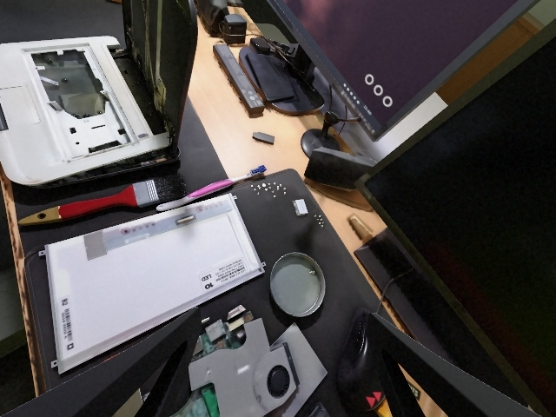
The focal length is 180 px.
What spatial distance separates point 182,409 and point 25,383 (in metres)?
0.950

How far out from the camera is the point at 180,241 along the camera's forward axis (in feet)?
0.880

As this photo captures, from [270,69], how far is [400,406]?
0.577m

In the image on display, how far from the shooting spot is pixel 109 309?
0.219 metres

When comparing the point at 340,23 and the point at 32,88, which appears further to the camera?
the point at 340,23

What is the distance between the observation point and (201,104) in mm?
386

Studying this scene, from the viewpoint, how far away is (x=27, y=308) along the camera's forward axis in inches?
8.17

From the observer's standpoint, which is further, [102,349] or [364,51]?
[364,51]

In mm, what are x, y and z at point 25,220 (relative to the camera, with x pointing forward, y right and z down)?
(228, -312, 14)

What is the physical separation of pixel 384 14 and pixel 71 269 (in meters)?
0.568

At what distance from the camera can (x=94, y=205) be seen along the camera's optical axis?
9.92 inches

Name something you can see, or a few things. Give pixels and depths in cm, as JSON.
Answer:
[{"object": "red handled paint brush", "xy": [150, 192], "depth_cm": 27.8}, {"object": "shallow round container", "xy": [293, 282], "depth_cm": 29.3}, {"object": "laptop battery", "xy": [247, 89], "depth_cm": 41.2}, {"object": "white laptop screen panel", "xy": [175, 274], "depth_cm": 25.1}]

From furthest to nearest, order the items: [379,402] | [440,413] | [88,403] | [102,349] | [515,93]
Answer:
[440,413]
[379,402]
[102,349]
[515,93]
[88,403]

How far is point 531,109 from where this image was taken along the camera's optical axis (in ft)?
0.578

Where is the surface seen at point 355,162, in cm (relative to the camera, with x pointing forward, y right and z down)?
(34.3, 14.5, -8.5)

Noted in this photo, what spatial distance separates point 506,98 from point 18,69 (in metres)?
0.641

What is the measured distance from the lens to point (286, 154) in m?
0.400

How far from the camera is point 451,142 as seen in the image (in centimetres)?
22.3
